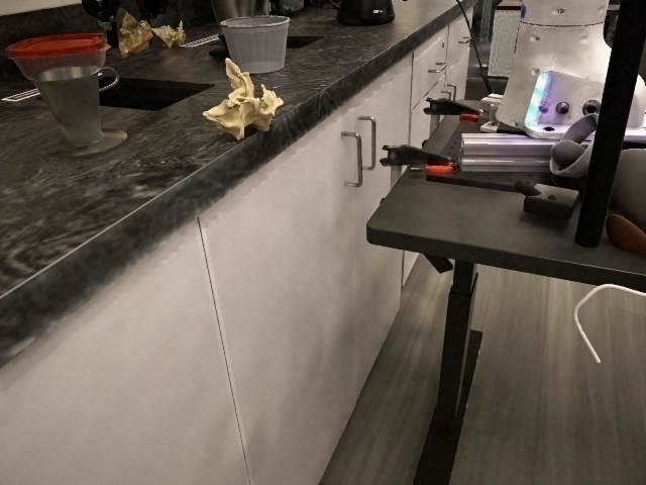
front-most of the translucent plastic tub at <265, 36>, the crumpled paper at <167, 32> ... translucent plastic tub
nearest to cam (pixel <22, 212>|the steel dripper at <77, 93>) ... pixel <22, 212>
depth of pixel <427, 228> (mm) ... 626
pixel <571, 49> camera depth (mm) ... 672
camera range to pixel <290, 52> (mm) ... 993
